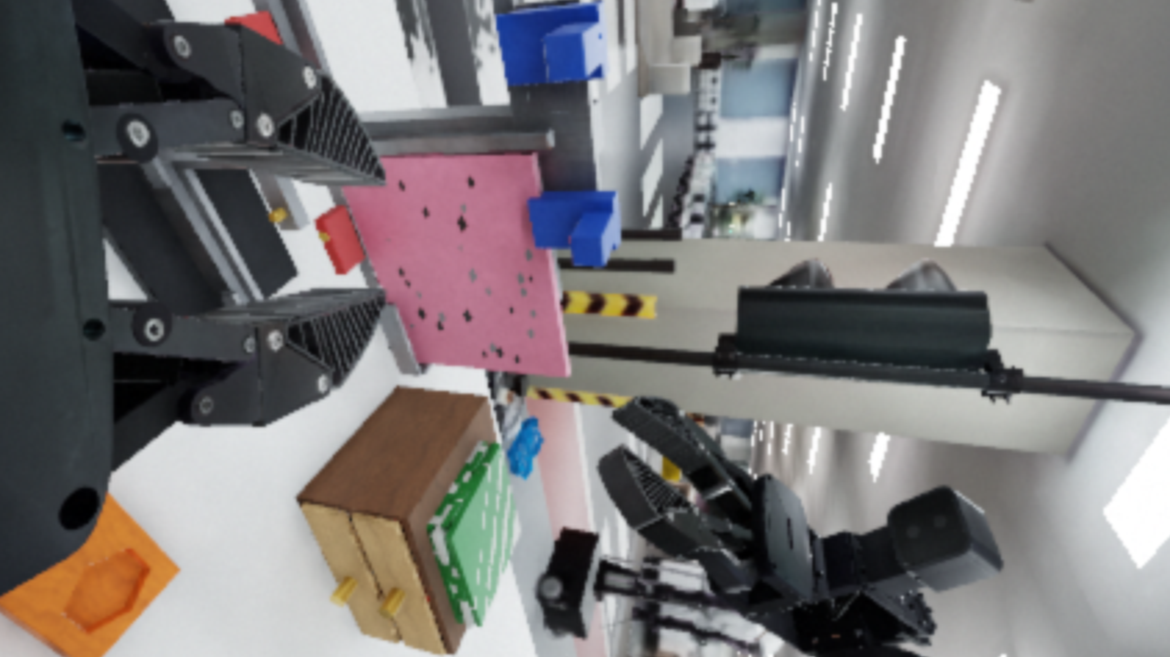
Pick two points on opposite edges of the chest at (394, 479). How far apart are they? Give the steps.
True size ≈ 27.5 cm
Endpoints: (369, 637), (410, 386)
Size in the image = √((410 − 369)² + (637 − 386)²) = 254 px
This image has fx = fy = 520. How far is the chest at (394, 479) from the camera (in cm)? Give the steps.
Depth = focal length × true size / size in the image = 520 × 27.5 / 254 = 56.3 cm
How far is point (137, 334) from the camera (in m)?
0.089
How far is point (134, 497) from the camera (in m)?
0.357
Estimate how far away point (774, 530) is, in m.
0.359
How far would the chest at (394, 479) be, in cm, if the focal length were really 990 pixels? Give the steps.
Depth = focal length × true size / size in the image = 990 × 27.5 / 254 = 107.2 cm
